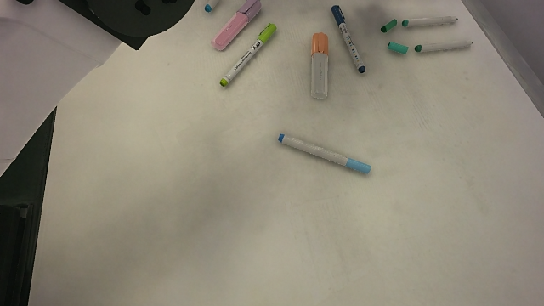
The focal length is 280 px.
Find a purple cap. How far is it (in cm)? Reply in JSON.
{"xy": [248, 9], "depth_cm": 46.2}
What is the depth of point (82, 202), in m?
0.323
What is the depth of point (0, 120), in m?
0.147
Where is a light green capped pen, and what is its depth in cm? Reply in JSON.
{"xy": [247, 54], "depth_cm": 42.7}
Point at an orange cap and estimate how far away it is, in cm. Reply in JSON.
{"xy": [321, 43], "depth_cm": 43.9}
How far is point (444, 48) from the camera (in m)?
0.481
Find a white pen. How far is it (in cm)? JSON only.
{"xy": [333, 157], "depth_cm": 36.5}
